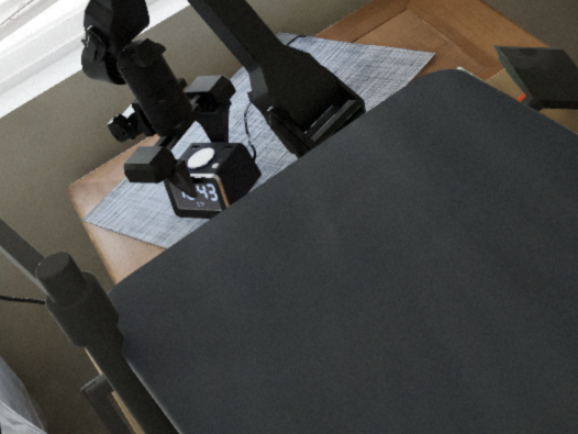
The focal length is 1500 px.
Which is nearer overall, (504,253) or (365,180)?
(504,253)

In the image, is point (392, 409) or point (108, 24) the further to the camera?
point (108, 24)

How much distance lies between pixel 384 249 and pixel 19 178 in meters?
1.228

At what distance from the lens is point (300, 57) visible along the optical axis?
1618 millimetres

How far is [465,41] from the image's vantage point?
2067 mm

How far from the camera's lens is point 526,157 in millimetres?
1178

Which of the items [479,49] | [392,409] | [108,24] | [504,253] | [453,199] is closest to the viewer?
[392,409]

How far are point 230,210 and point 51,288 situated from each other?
0.199 metres

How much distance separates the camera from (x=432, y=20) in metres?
2.148

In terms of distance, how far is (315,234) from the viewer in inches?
47.95

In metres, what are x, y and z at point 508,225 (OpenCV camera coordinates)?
(0.164, 0.007, 1.122)

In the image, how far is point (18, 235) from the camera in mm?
1304

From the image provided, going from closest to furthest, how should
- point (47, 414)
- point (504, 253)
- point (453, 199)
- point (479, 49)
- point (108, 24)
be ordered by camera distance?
point (504, 253)
point (453, 199)
point (108, 24)
point (479, 49)
point (47, 414)

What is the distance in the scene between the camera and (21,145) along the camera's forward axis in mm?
2265

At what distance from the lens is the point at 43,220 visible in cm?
233.3

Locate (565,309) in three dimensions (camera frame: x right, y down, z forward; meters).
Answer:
(0.189, 0.063, 1.026)

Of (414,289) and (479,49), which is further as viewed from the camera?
(479,49)

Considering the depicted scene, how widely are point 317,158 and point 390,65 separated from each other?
817 millimetres

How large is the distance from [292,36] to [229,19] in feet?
2.262

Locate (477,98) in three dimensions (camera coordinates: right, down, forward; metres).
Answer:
(0.160, -0.101, 1.273)

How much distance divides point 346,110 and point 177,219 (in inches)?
18.61

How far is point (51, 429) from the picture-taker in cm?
251.0

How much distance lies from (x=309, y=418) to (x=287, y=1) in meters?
1.347
